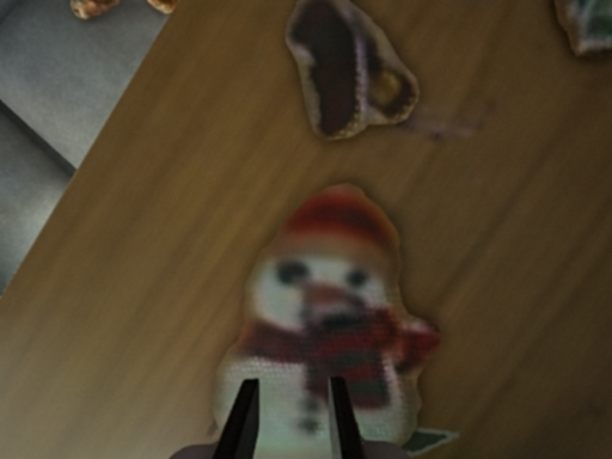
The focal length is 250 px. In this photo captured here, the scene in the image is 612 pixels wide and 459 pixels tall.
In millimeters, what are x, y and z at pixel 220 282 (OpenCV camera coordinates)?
(-43, 27, 127)

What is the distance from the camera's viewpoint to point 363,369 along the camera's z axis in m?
0.125

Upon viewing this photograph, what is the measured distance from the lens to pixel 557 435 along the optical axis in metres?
0.129

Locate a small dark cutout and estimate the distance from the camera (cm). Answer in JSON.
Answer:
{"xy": [338, 66], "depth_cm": 12.1}

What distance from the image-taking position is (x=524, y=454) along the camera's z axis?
12.9 cm

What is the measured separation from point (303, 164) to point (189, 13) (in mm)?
91

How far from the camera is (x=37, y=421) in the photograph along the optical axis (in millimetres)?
130

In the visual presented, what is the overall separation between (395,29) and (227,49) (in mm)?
82

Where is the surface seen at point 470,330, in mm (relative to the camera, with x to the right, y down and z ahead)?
(83, 51, 127)

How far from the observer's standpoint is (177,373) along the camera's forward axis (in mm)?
129

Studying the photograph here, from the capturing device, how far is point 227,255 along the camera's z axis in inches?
4.99

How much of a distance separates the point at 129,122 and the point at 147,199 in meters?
0.038

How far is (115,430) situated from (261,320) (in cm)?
9.6

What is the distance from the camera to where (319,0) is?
0.393 feet

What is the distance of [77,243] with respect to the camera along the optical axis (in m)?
0.127
